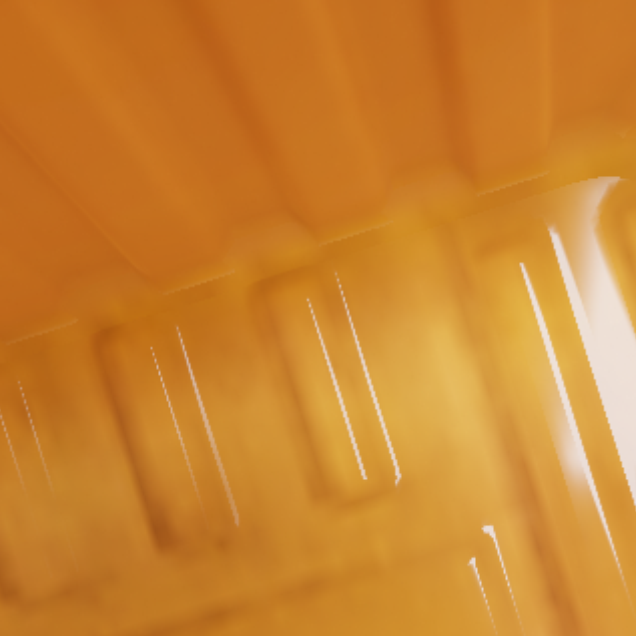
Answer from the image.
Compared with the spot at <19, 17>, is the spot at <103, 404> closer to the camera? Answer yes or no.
no
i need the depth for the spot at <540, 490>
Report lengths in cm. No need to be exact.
13 centimeters
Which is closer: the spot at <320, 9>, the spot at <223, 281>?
the spot at <320, 9>
